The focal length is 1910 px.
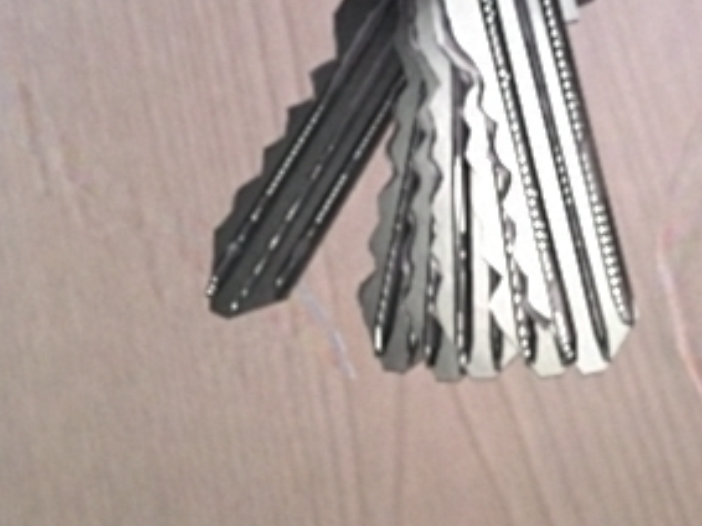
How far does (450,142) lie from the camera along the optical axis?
0.481ft

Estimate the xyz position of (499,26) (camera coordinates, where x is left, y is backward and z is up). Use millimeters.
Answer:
(-11, -145, 18)

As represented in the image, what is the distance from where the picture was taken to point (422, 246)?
0.477 ft

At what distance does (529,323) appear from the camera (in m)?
0.14

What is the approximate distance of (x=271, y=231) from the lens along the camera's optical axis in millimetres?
149

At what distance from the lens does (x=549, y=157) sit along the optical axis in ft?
0.47

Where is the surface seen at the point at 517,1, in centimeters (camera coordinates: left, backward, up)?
(-1.3, -14.5, 2.0)

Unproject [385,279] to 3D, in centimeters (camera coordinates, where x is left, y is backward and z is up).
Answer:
(-0.3, -14.6, -0.1)

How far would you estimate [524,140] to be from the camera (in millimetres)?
142

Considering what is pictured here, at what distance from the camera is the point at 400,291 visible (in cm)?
14.6

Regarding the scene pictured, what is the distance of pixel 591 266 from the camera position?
13.9cm

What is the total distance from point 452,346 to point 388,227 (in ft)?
0.04

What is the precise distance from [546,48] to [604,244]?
0.65 inches

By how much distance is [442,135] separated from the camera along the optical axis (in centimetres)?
14.7
